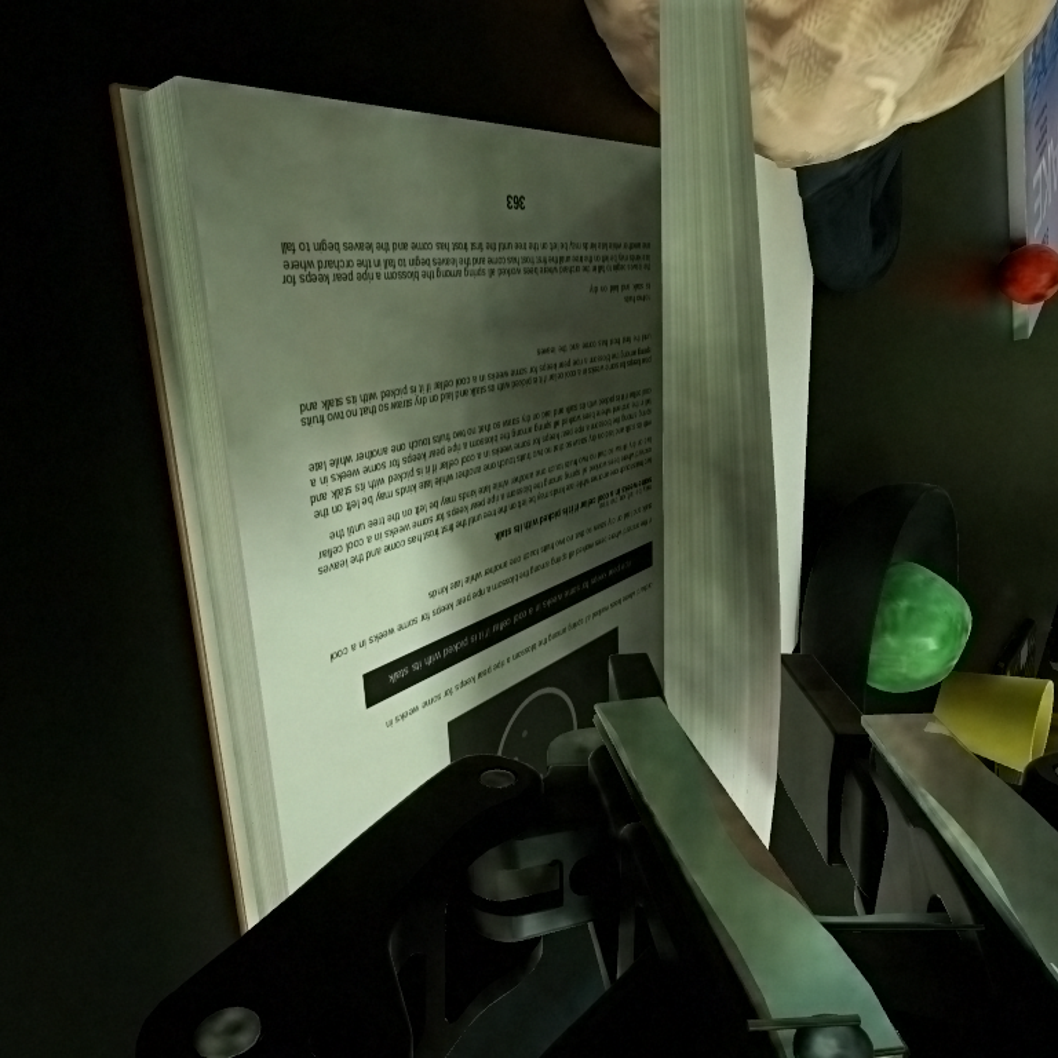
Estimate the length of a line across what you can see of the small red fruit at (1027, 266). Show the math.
Actual span ≈ 4.6 cm
Edge pixels: (1018, 248), (1044, 300)
Span in pixels = √((1044 - 1018)² + (300 - 248)²) = 58 px
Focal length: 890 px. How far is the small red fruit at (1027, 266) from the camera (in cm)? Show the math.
Distance = focal length × actual span / span in pixels = 890 × 4.6 / 58 = 70.6 cm
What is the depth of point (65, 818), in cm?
19.0
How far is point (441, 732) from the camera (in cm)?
24.0
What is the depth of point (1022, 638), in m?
0.989
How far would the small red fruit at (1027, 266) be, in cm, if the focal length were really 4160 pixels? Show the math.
Distance = focal length × actual span / span in pixels = 4160 × 4.6 / 58 = 329.9 cm
